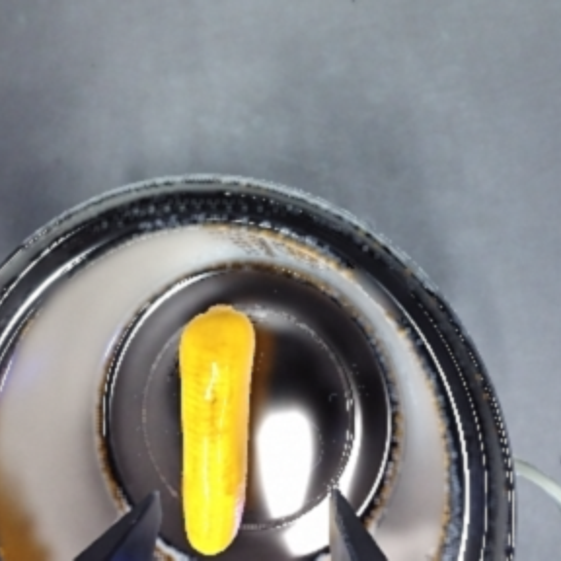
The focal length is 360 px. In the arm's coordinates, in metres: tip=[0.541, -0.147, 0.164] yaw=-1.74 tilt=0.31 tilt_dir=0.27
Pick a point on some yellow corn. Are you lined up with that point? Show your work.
Yellow corn: pixel (213, 464)
Spot straight below the gripper: (285, 421)
Gap right in the image ≈ -0.032 m
Gap up in the image ≈ -0.013 m
Image right, in the arm's axes = (cos(yaw), sin(yaw)) = (cos(-1.74), sin(-1.74)) = (-0.168, -0.986)
Image up, in the arm's axes = (-sin(yaw), cos(yaw)) = (0.986, -0.168)
Move = gap right × image right + gap up × image up = -0.032 × (-0.168, -0.986) + (-0.013) × (0.986, -0.168) = (-0.007, 0.034) m
Target = tip + move = (0.541, -0.147) + (-0.007, 0.034) = (0.534, -0.113) m
Distance to move = √((-0.007)² + 0.034²) = 0.035 m
Lined up (within 0.02 m)? 0.035 ≥ 0.02, so no
